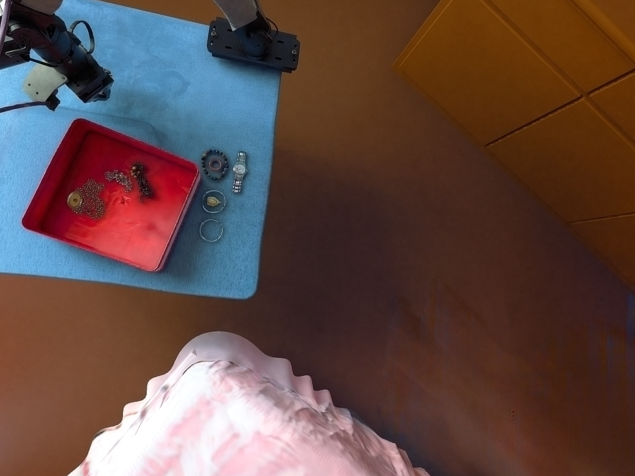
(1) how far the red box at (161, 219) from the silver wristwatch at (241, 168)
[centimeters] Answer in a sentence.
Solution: That's roughly 20.4 cm.
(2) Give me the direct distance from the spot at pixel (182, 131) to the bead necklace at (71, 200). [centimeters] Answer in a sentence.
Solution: It comes to 26.1 cm.
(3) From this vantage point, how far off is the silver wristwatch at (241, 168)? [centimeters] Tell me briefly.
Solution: Depth: 85.7 cm.
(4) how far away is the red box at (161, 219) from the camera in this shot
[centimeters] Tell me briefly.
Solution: 81.6 cm, roughly.
